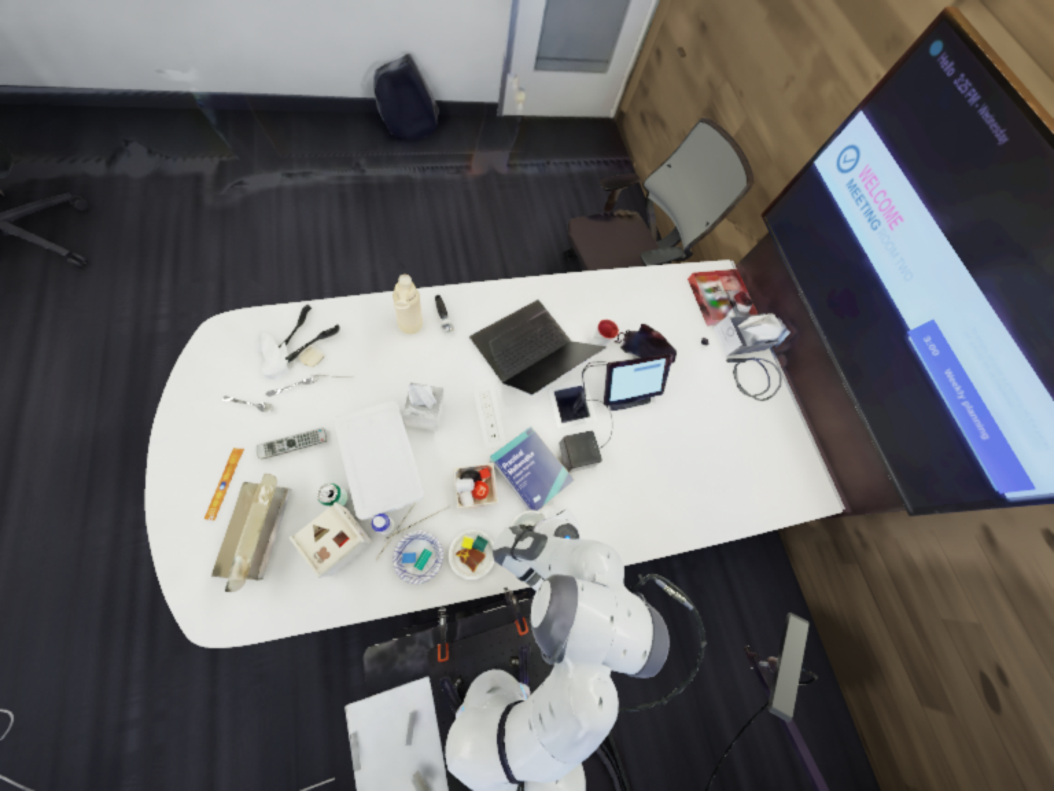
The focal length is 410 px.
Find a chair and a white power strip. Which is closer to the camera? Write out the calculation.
Chair: pixel (703, 172), depth ≈ 205.8 cm
White power strip: pixel (485, 396), depth ≈ 152.8 cm
Compare the depths: 152.8 < 205.8
Answer: white power strip
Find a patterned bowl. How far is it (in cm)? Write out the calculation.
Position in the image: (419, 577)
Endpoints: (392, 556), (443, 556)
Span in the image = 443 − 392 = 51 px
True span ≈ 15.1 cm
Depth = focal length × true span / span in the image = 410 × 15.1 / 51 = 121.4 cm
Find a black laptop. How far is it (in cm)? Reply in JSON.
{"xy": [540, 353], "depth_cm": 161.8}
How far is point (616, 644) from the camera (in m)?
0.596
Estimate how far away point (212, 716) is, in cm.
163.8
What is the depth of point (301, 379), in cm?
142.8
